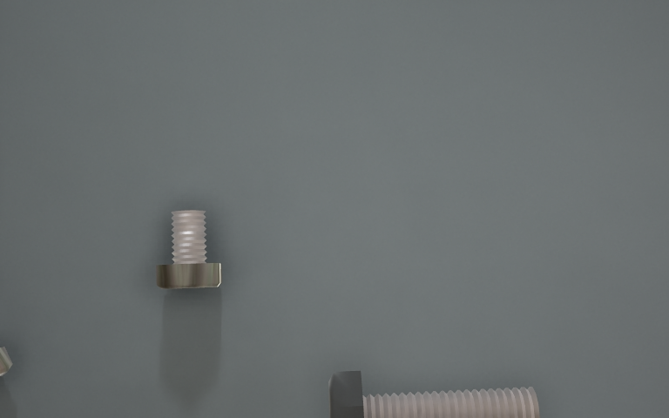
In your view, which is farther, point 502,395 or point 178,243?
point 178,243

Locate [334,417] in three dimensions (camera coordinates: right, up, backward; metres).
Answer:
(0.000, -0.024, -0.089)

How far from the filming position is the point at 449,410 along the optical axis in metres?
0.092

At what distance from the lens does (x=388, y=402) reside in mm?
93

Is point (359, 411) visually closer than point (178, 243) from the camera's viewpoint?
Yes

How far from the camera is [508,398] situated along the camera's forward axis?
93 millimetres

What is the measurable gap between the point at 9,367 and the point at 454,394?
0.078 m

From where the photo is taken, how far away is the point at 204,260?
131 millimetres

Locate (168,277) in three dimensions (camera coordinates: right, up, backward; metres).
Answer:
(-0.027, -0.011, -0.127)

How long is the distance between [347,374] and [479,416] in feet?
0.054

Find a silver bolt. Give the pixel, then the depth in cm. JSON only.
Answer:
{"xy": [191, 231], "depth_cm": 12.9}

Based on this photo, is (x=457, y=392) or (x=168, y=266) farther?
(x=168, y=266)

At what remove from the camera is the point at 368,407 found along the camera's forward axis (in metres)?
0.093

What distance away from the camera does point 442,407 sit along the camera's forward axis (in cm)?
9.2

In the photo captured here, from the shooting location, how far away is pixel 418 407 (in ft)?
0.303

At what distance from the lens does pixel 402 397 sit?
9.4 cm
